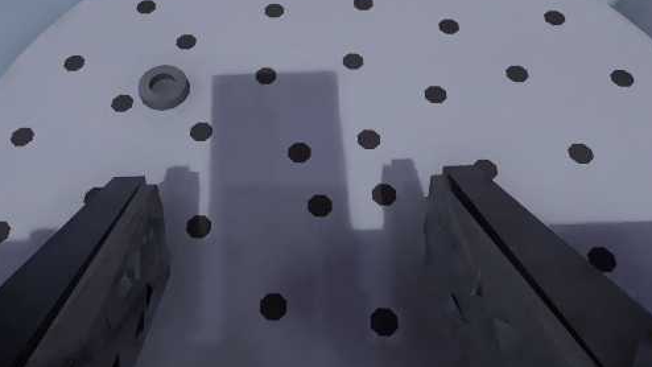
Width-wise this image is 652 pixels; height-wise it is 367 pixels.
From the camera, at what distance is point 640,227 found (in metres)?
0.10

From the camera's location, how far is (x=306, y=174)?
0.10 metres

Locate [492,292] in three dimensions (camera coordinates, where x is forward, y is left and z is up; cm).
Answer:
(4.8, -1.6, -1.0)

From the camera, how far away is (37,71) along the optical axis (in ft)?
0.36

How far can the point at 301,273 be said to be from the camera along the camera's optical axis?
91mm

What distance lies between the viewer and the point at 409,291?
90 mm

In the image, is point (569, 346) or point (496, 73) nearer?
point (569, 346)

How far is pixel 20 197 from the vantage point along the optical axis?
96 millimetres

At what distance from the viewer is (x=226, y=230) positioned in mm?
94

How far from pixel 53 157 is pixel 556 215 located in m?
0.10

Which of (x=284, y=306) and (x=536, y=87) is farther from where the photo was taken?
(x=536, y=87)

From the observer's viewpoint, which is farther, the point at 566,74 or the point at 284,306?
the point at 566,74

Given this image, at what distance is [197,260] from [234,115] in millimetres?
34

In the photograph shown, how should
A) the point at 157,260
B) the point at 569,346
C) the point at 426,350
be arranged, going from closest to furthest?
1. the point at 569,346
2. the point at 157,260
3. the point at 426,350

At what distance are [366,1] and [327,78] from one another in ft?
0.09

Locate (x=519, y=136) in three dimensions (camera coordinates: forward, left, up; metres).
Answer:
(0.107, -0.041, 0.010)

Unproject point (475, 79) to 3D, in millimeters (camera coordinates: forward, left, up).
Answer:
(114, -34, 24)

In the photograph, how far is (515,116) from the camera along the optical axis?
10.9 cm

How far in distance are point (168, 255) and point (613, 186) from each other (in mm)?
87

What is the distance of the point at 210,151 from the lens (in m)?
0.10

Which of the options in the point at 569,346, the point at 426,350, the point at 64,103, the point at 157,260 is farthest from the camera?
the point at 64,103

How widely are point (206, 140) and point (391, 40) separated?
0.05 metres
